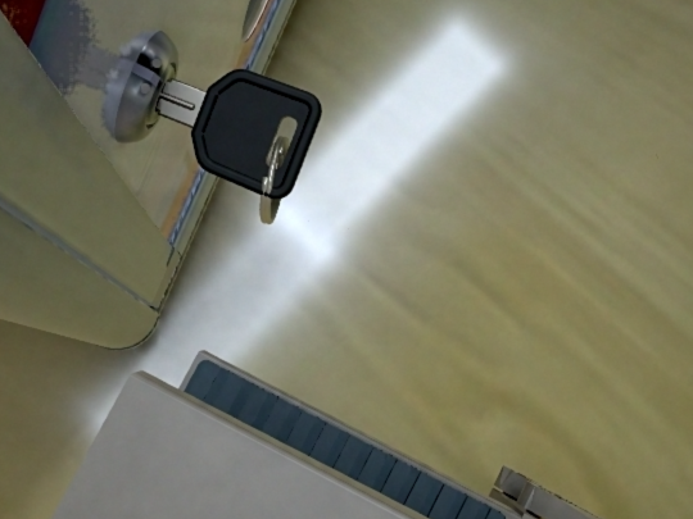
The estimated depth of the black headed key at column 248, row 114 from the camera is 0.189 meters.
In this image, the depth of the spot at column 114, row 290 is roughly 0.230 meters.
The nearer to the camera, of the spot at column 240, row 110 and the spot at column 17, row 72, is the spot at column 17, row 72.
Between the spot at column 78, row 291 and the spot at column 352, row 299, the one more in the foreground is the spot at column 78, row 291.
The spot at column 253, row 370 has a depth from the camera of 0.332 meters.
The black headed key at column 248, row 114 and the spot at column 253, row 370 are 0.156 meters apart.
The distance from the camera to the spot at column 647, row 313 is 0.346 meters.
